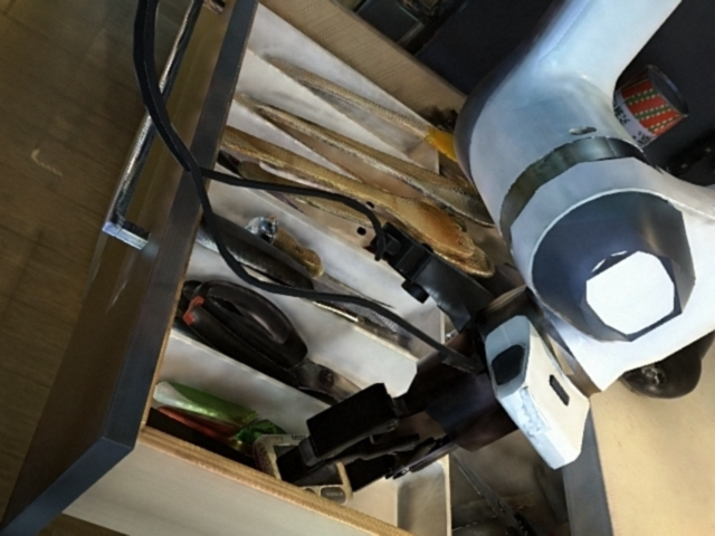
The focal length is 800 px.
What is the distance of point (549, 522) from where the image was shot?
31.17 inches

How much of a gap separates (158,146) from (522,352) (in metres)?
0.386

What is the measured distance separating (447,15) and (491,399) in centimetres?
59.9

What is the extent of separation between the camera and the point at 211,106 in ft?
2.037

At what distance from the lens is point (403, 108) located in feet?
3.198

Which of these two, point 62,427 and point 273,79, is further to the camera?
point 273,79

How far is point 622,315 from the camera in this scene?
0.444 metres

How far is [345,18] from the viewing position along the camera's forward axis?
926 mm

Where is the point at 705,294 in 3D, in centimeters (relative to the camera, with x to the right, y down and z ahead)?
(20.6, 1.5, 47.1)

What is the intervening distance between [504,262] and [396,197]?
26.5 centimetres

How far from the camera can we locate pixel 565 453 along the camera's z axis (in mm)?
472

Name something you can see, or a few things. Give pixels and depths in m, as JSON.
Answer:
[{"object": "scissors", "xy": [216, 326], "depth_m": 0.604}, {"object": "wooden spoon", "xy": [463, 206], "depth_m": 0.899}]

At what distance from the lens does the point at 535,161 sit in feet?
1.468

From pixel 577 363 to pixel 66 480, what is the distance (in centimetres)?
31.0

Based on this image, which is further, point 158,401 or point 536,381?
point 158,401

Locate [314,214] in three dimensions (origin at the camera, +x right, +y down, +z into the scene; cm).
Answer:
(-4.4, -5.4, 81.7)

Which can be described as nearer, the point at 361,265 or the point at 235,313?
the point at 235,313

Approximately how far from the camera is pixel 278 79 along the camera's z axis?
840 mm
